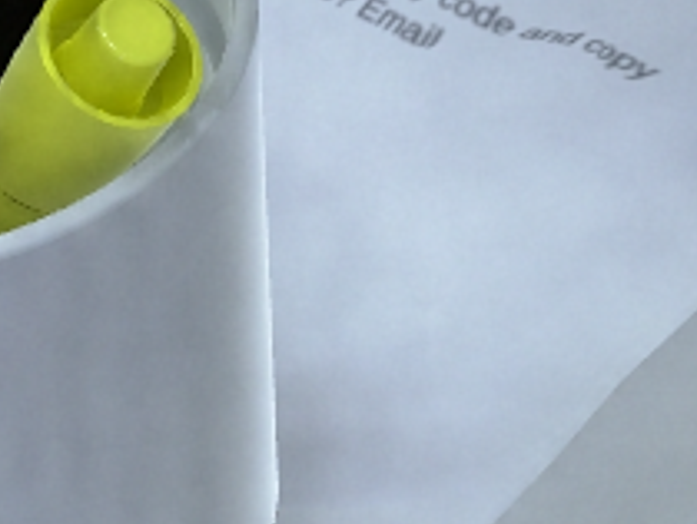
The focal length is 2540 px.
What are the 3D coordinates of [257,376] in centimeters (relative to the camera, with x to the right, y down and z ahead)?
(-1.1, 1.4, 31.1)

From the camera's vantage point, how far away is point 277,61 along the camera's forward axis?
46.2cm

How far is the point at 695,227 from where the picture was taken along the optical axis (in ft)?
1.400

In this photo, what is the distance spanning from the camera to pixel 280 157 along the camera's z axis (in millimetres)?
442

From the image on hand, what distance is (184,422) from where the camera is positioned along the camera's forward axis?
0.963 feet

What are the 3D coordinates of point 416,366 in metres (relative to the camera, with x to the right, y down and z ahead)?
(0.011, 0.017, 0.403)

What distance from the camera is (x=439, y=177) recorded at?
0.437 meters

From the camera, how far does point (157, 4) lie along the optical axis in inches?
10.38

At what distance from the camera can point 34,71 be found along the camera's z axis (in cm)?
26.2

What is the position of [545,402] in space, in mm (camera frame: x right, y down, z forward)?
(30, 22, 394)

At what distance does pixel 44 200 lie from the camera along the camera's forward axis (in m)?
0.277

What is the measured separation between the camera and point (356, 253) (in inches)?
16.68

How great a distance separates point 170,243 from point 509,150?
0.175m
